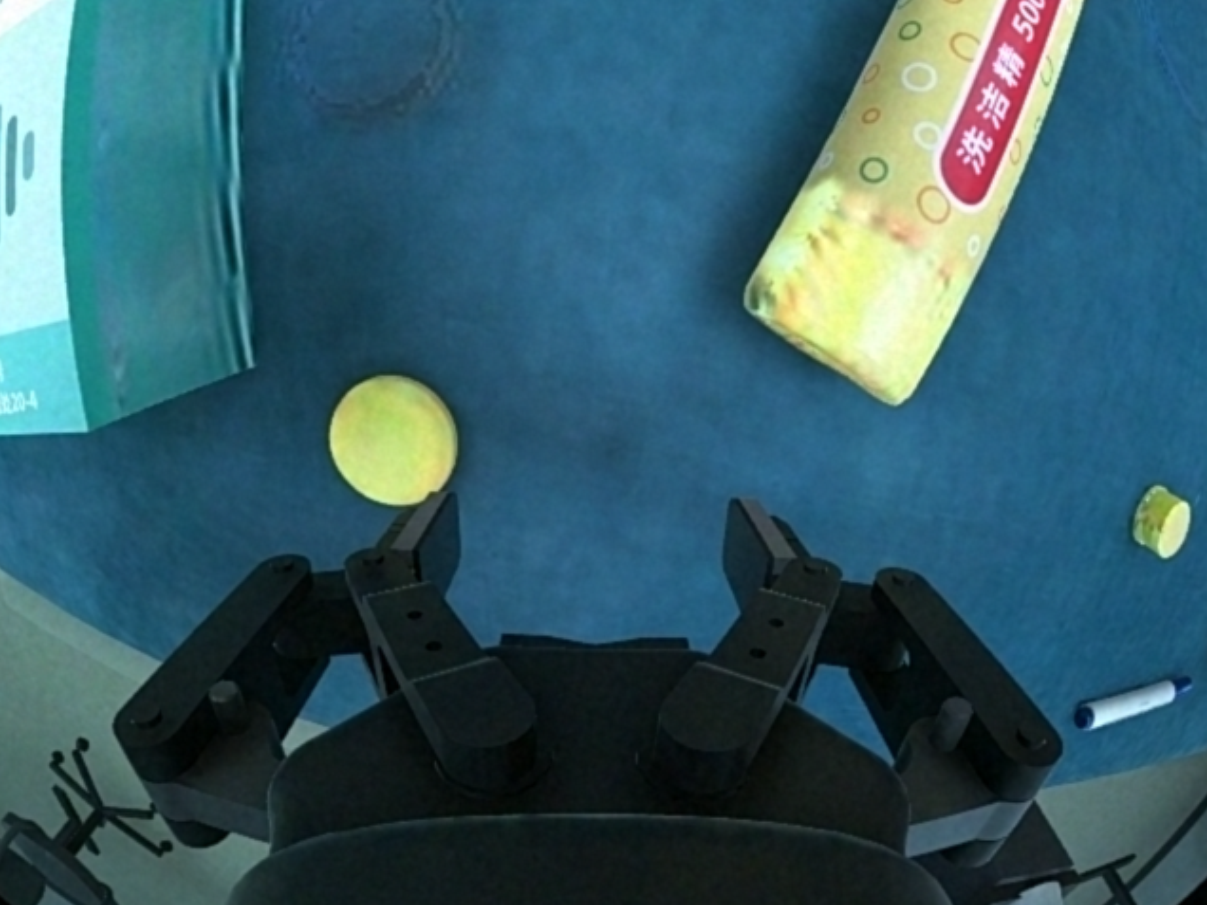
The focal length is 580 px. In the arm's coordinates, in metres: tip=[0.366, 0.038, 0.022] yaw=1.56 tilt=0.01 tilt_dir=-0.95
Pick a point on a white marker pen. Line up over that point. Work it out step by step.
White marker pen: pixel (1160, 691)
Going straight down, the gripper lands at: (594, 461)
Error right in the picture ≈ 0.412 m
Error up in the picture ≈ -0.163 m
Picture right, in the arm's axes = (cos(yaw), sin(yaw)) = (cos(1.56), sin(1.56)) = (0.011, 1.000)
Picture up, in the arm's axes = (-sin(yaw), cos(yaw)) = (-1.000, 0.011)
Move = error right × picture right + error up × picture up = 0.412 × (0.011, 1.000) + (-0.163) × (-1.000, 0.011) = (0.168, 0.410) m
Target = tip + move = (0.366, 0.038) + (0.168, 0.410) = (0.534, 0.448) m
Distance to move = √(0.168² + 0.410²) = 0.443 m
Lined up before the move (within 0.02 m)? 0.443 ≥ 0.02, so no
